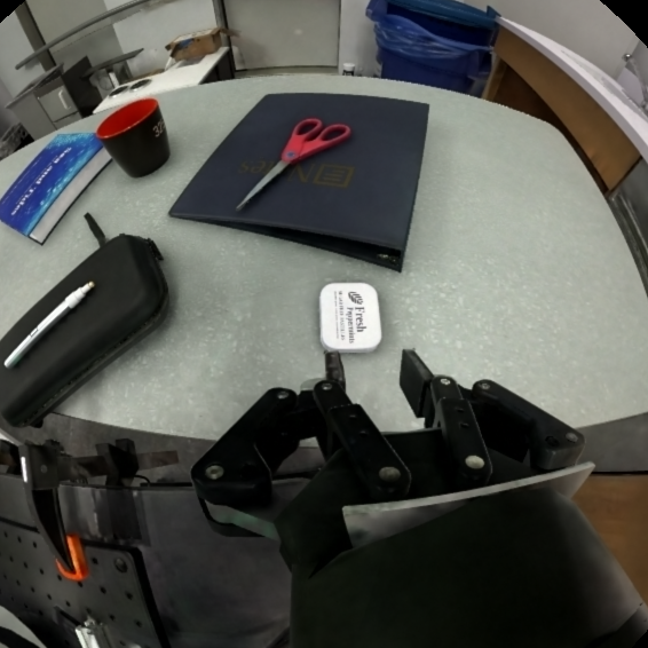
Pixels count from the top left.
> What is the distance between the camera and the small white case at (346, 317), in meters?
It's roughly 0.247 m from the lens.
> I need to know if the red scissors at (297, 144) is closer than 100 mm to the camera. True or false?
False.
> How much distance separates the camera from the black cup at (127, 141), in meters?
The black cup at (127, 141) sits about 0.267 m away.
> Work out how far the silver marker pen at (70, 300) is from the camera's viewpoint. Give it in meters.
About 0.195 m.
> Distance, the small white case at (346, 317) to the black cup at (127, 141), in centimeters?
About 33.1 cm.
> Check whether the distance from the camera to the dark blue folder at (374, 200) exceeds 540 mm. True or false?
False.
